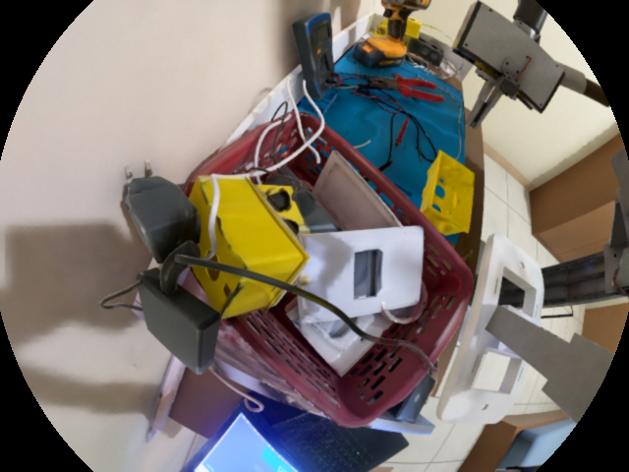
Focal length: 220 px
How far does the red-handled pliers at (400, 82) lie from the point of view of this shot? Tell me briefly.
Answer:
Its depth is about 343 millimeters.
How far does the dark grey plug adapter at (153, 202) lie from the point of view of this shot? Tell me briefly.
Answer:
Its depth is about 111 millimeters.
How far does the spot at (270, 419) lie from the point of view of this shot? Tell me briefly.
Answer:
Its depth is about 321 millimeters.
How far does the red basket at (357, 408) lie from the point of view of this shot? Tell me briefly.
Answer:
Its depth is about 155 millimeters.
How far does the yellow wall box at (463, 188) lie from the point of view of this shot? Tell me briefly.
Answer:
Its depth is about 283 millimeters.
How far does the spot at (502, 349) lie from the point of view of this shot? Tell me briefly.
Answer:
Its depth is about 68 millimeters.
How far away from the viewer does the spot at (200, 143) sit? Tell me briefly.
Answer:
Looks like 187 millimeters.
